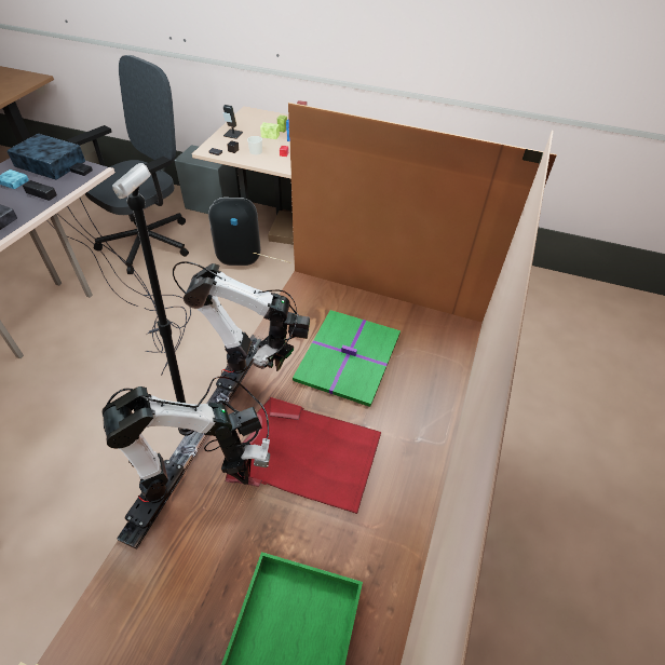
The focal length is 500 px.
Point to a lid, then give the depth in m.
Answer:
[329,363], 1.806 m

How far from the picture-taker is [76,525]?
2.171 metres

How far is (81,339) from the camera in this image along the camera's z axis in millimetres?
2876

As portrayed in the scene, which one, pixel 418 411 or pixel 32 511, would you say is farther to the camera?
pixel 32 511

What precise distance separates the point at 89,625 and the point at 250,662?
1.369 feet

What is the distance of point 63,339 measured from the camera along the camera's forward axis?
9.421 feet

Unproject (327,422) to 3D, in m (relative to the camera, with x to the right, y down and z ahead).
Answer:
(-0.016, 0.297, 1.658)

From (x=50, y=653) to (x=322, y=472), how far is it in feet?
2.637

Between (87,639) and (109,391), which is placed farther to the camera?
(109,391)

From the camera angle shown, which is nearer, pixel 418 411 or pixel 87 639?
pixel 87 639

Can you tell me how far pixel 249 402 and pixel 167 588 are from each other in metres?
0.605

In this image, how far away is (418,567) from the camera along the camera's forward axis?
4.482ft

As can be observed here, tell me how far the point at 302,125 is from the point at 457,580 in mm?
1431

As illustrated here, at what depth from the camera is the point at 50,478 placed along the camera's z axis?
2309 millimetres

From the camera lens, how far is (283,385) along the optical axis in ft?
5.770

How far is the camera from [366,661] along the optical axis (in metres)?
1.218

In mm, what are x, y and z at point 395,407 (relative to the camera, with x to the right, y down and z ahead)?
(215, 255, 1711)

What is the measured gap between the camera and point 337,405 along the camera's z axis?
1711 millimetres
